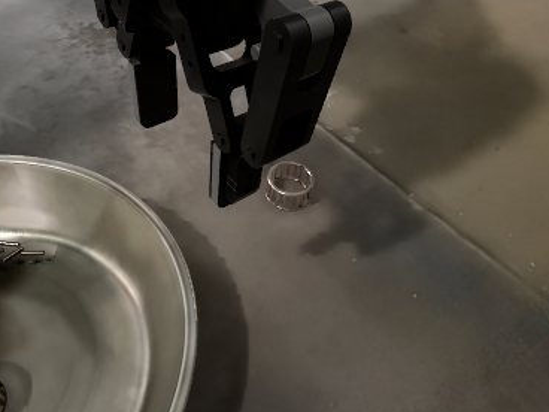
* **closest between pixel (431, 199) and pixel (251, 270):** pixel (251, 270)
* **estimated depth of the needle roller cage ring located at (290, 194) (centimeters):** 33.0
* **estimated depth of pixel (17, 79) (centimeters):** 40.8
